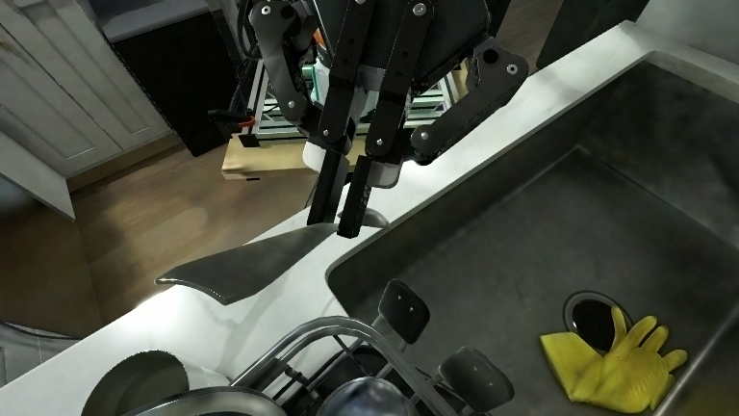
- What's the camera's distance to the cabinet door at (115,95) (inches)? Tell me briefly.
- It's roughly 54.0 in from the lens.
- If you measured straight from the cabinet door at (115,95) to the silver dish rack at (396,297) with a ruler, what would you get (inches)? Tell me briefly.
- roughly 67.5 in
- Taking depth into account, what's the distance between pixel (225,187) and the yellow rubber glove at (633,381) (inches)? Tell me briefly.
- 65.1 in or so.
- Is the silver dish rack at (396,297) nearer to the point the photo was taken from than the yellow rubber glove at (633,381)? Reply YES or NO.
- YES
- Distance of pixel (37,221) relative to pixel (397,60) (inches)? Tell me briefly.
- Straight line: 60.6 in.
- What's the depth of pixel (185,398) in this frame (inches)? Tell me briefly.
- The camera is 6.0 in from pixel (185,398).
- Pixel (37,221) is less than 90 in from camera, true? Reply YES or NO.
- YES
